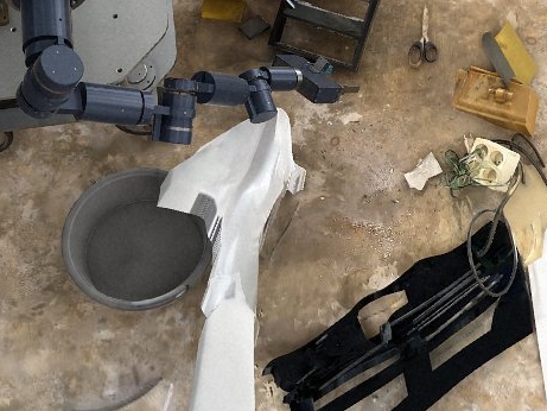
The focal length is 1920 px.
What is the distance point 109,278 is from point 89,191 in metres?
0.20

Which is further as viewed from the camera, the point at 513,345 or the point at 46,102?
the point at 513,345

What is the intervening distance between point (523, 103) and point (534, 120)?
0.153ft

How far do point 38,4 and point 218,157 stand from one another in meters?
0.63

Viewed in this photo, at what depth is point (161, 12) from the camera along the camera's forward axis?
4.26 m

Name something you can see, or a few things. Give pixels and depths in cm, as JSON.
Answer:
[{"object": "amber-brown tray", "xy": [472, 93], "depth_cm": 455.8}, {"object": "dark grey cable", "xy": [500, 208], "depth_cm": 433.2}]

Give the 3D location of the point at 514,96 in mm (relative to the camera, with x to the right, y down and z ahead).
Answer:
(570, -257, 4529)

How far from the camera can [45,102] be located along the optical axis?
3883mm

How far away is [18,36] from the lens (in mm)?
4270

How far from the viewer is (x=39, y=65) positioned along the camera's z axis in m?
3.83

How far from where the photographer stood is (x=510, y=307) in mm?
4281

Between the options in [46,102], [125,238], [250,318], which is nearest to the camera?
[46,102]

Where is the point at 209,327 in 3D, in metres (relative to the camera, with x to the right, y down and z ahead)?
(-0.138, 0.263, 4.149)

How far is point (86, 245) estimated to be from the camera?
4.48 metres

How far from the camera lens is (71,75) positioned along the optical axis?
3.85 meters

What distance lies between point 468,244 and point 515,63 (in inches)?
20.78

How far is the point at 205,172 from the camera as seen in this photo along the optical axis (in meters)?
4.34

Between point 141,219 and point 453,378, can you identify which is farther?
point 141,219
